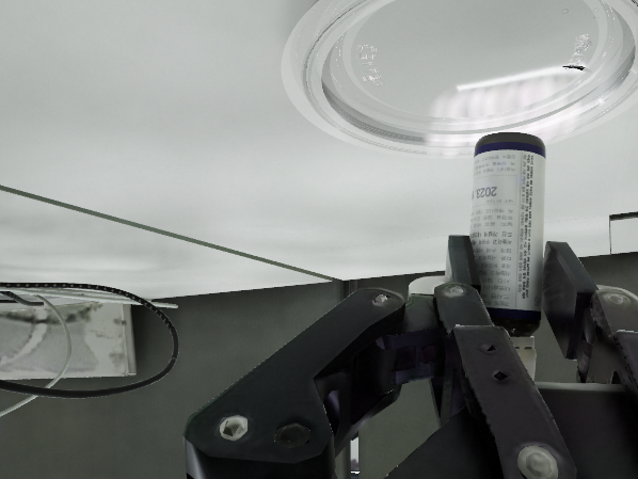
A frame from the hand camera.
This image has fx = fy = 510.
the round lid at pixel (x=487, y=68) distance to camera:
182 millimetres
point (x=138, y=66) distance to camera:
203 millimetres
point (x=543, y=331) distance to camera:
563 millimetres
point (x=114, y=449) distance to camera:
870 millimetres
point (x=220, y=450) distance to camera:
83 millimetres
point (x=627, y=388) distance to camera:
86 millimetres
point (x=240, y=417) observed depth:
89 millimetres
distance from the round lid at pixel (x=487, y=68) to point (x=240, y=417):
152 millimetres
